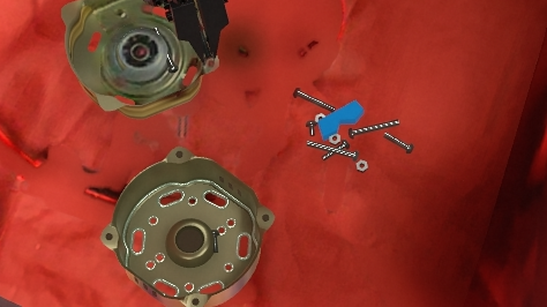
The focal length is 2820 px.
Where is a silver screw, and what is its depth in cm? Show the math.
Position in the image: (309, 143)
Opposite edges: (307, 145), (358, 156)
Size in pixels = sqrt((358 - 307)^2 + (156 - 145)^2) = 52 px
Actual size ≈ 2.9 cm
Distance from the camera = focal length * actual size / size in pixels = 2820 * 2.9 / 52 = 157.3 cm
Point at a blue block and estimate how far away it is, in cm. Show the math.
Position in the image: (351, 111)
Opposite edges: (319, 131), (362, 107)
Size in pixels = sqrt((362 - 319)^2 + (131 - 107)^2) = 49 px
Actual size ≈ 2.7 cm
Distance from the camera = focal length * actual size / size in pixels = 2820 * 2.7 / 49 = 155.4 cm
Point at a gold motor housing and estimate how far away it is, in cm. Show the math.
Position in the image: (122, 65)
Opposite edges: (63, 5), (184, 102)
Size in pixels = sqrt((184 - 63)^2 + (102 - 5)^2) = 155 px
Actual size ≈ 8.7 cm
Distance from the camera = focal length * actual size / size in pixels = 2820 * 8.7 / 155 = 158.3 cm
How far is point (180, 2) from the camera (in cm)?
147.7
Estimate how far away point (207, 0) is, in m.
1.49
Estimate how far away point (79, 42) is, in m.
1.60
